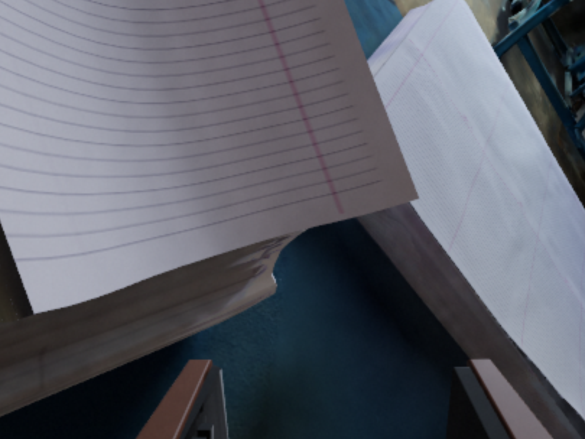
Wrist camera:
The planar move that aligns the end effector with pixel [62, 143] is 4.3 inches left and 1.7 inches up.
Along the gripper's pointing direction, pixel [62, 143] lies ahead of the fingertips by 4.4 inches.
